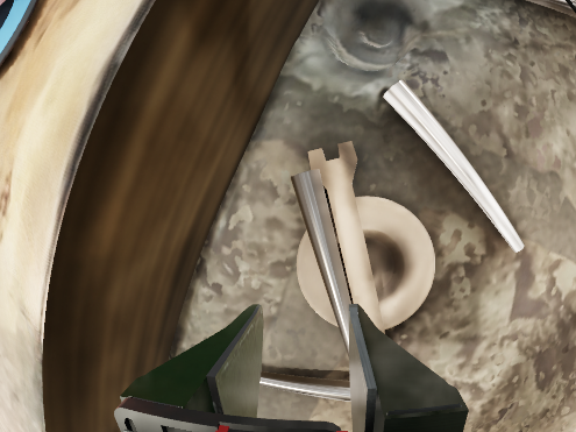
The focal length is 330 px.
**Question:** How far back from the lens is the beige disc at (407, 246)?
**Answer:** approximately 220mm

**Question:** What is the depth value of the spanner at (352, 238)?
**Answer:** approximately 225mm

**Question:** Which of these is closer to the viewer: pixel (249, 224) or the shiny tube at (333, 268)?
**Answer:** the shiny tube at (333, 268)

